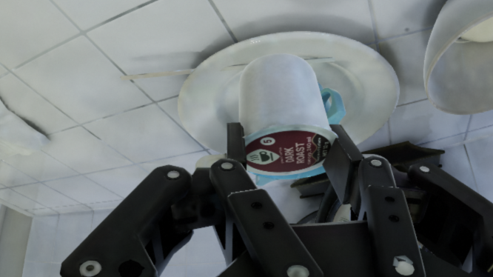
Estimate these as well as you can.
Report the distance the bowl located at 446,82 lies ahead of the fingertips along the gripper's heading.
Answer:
Around 10.5 cm to go.
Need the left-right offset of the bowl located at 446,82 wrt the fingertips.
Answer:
From here, 16.5 cm to the right.
